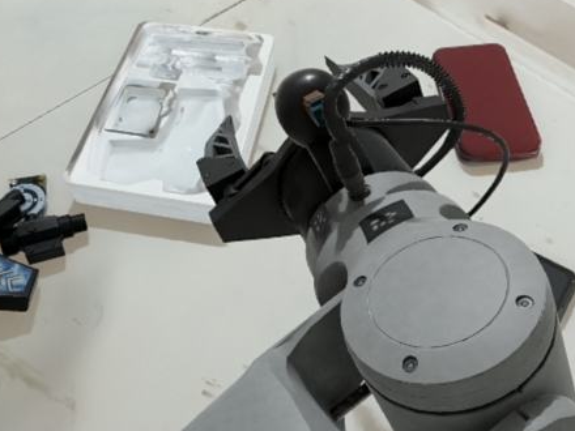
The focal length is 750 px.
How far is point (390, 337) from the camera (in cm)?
26.3
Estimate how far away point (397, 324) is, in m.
0.266
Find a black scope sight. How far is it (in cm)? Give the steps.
Position in the image: (43, 244)
Edge pixels: (0, 246), (87, 224)
Apparent size = √((87 − 0)² + (246 − 224)²) = 90 px
True size ≈ 7.6 cm
Distance from the camera = focal length × true size ÷ apparent size = 750 × 7.6 ÷ 90 = 63.3 cm
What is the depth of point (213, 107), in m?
0.781
